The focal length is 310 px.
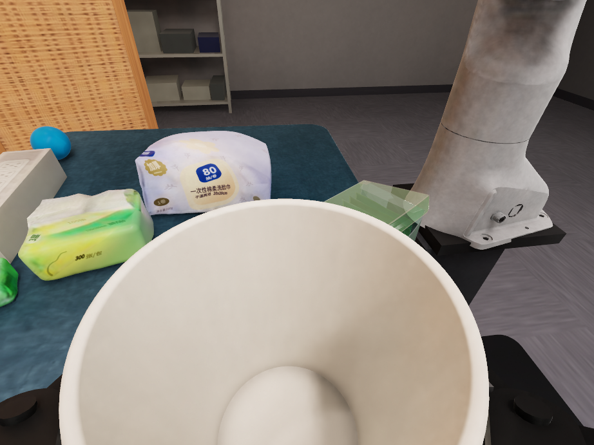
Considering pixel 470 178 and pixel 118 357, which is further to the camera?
pixel 470 178

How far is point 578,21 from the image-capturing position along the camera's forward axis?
1.189 feet

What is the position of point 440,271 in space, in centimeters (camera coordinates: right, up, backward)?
(3.0, -1.1, -6.5)

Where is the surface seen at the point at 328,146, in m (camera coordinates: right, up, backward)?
(0.075, 0.177, -0.743)

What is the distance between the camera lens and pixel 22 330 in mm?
326

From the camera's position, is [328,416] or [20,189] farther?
[20,189]

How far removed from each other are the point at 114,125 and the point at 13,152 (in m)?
0.592

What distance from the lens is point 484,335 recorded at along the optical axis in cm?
120.1

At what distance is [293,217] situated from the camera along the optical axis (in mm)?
87

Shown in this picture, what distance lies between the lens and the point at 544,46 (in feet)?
1.149

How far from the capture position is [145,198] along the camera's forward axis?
47.8cm

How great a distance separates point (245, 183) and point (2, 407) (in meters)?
0.451

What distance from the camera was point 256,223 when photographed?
8.7 centimetres

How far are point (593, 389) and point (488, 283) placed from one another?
0.502m

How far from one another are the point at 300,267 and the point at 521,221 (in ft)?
1.689

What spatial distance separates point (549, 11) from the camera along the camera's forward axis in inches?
14.09

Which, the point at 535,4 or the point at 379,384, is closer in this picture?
the point at 379,384
